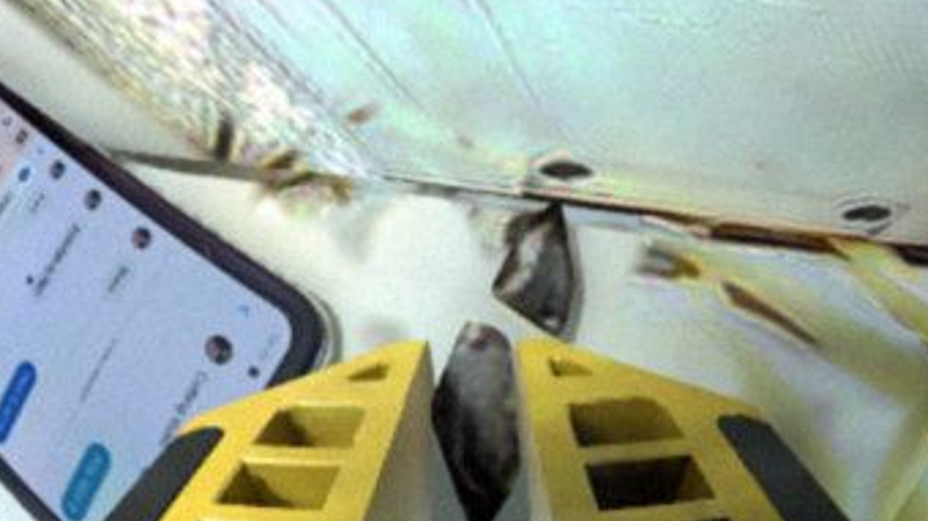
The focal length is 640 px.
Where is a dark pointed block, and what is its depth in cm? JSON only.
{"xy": [484, 391], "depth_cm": 9.3}
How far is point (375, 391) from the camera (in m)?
0.07
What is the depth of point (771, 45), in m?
0.07
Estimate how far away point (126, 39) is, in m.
0.08
